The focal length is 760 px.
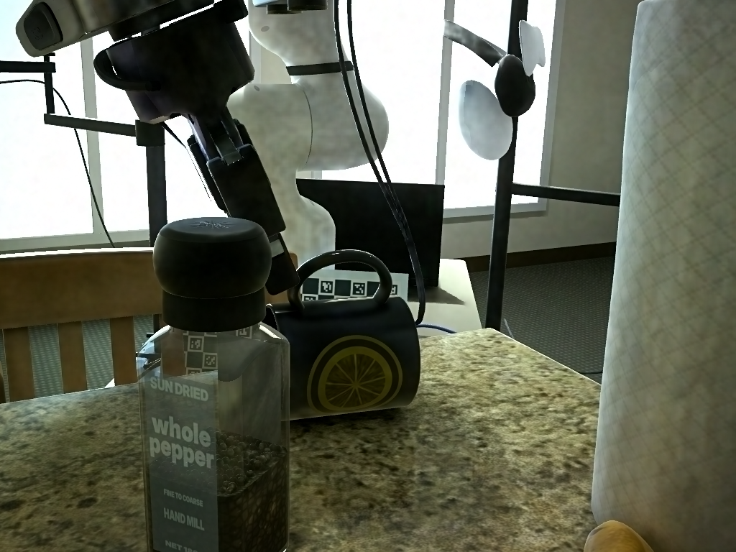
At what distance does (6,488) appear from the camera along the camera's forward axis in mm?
445

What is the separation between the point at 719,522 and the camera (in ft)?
1.174

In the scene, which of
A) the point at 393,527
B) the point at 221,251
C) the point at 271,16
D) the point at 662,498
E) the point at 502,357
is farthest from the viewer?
the point at 271,16

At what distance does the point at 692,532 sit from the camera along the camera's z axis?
366 millimetres

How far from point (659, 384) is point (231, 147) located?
255mm

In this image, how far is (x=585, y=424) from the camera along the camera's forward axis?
550 millimetres

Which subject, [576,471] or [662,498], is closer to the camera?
[662,498]

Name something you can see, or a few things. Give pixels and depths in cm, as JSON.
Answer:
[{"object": "black mug", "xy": [382, 343], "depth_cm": 51.8}]

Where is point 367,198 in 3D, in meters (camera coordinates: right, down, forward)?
(-0.001, -0.166, 1.625)

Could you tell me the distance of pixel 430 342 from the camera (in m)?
0.705

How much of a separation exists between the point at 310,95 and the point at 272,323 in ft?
1.428

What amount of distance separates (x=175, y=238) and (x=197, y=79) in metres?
0.133

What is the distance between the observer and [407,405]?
0.550 meters

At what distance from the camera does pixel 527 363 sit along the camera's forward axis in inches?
26.05

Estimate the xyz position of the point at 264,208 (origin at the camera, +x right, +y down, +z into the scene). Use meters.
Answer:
(-0.059, -0.038, 0.431)

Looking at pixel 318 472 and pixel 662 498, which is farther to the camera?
pixel 318 472

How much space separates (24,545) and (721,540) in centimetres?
34.9

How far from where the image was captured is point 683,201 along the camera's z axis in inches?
13.42
